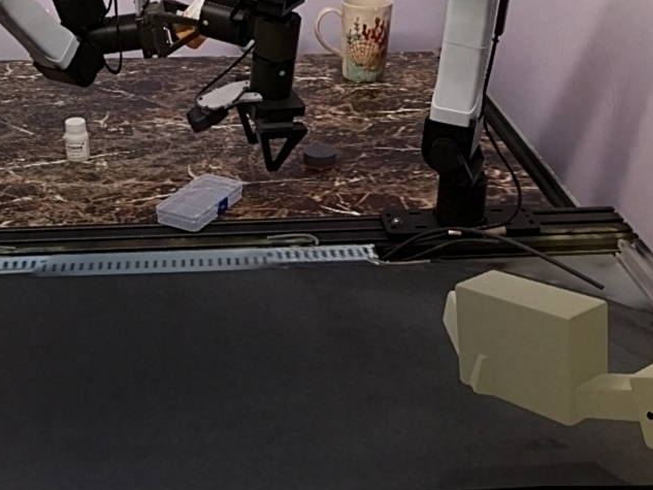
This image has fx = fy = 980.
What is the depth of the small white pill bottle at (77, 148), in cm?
152.1
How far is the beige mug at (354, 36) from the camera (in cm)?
176.1
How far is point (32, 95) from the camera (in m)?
1.707
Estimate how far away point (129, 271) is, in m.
1.166
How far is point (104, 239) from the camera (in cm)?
125.4
